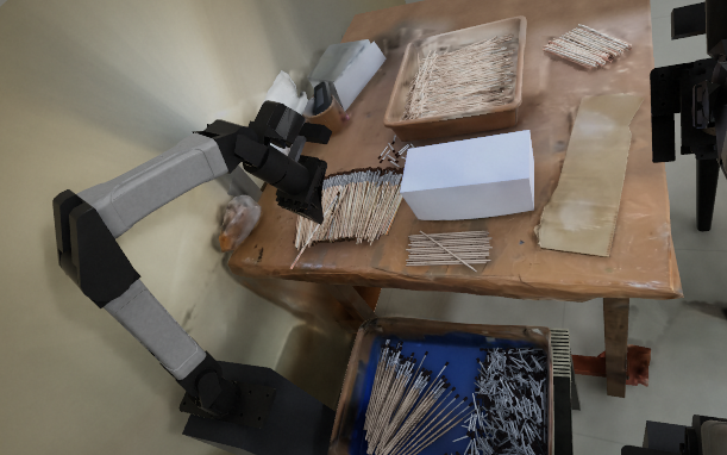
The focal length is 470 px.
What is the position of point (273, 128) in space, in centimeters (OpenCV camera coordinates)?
(-14.2, -15.7, 73.7)

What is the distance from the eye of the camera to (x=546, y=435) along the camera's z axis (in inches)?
33.54

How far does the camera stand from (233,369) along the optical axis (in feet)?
2.95

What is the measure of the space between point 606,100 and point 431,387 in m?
0.68

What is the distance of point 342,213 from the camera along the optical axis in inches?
39.15

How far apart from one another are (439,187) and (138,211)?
1.577 feet

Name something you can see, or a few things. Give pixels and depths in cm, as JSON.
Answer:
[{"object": "tan cardboard strip", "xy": [588, 217], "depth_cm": 78.0}, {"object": "stick tray", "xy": [444, 95], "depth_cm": 108.0}, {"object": "white box", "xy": [446, 192], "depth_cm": 83.2}, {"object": "blue tray", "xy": [367, 349], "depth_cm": 105.3}]

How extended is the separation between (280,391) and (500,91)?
767 millimetres

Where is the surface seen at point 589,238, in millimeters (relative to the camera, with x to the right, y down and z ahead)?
(368, 18, 757)

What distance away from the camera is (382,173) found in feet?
3.35

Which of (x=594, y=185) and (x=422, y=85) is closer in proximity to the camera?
(x=594, y=185)

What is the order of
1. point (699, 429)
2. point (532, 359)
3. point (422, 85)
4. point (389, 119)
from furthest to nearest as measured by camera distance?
point (422, 85) → point (389, 119) → point (532, 359) → point (699, 429)

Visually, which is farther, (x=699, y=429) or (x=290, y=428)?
(x=290, y=428)

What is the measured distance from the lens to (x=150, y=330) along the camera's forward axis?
0.68 meters

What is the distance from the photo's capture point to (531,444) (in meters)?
0.83

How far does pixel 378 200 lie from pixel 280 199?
23.3 cm

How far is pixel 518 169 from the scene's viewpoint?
0.79 metres

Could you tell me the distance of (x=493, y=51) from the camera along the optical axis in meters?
1.11
